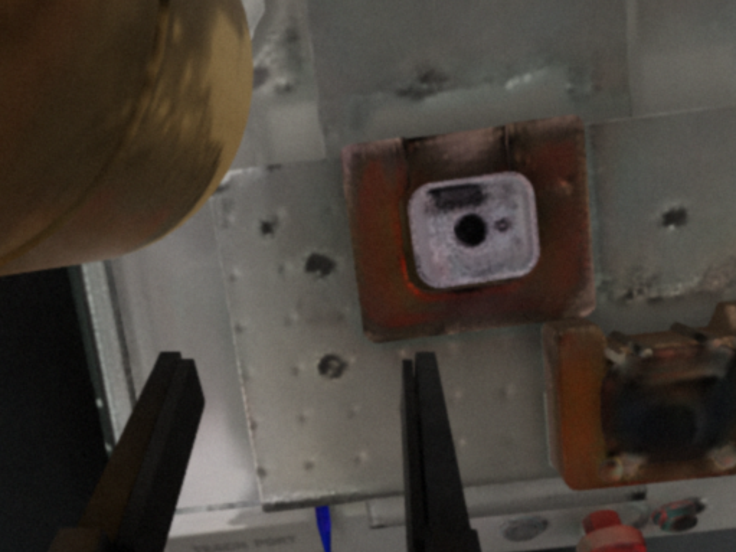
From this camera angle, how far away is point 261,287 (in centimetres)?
22.8

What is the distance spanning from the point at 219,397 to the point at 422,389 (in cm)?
18.1

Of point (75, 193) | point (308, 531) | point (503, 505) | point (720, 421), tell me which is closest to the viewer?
point (75, 193)

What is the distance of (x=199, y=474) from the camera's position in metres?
0.279

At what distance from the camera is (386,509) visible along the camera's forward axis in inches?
9.75

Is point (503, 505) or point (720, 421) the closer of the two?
point (720, 421)

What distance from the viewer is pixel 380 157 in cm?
21.0

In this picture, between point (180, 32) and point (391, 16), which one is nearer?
point (180, 32)

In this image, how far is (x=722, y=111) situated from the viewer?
0.220m

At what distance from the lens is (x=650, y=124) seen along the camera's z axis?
0.221m

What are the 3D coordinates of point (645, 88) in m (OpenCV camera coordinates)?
(0.118, -0.079, 0.261)

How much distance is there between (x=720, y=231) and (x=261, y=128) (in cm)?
18.7

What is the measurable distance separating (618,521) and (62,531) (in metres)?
0.280

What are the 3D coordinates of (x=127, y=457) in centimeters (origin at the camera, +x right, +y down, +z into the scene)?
(-4.2, 3.2, 10.4)

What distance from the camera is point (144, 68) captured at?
63 mm

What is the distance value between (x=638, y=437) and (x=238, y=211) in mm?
167

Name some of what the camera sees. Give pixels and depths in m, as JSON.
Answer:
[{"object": "dark round switch", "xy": [666, 515], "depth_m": 0.294}, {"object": "red emergency stop button", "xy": [604, 528], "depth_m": 0.282}]

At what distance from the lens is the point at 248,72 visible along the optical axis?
104 millimetres
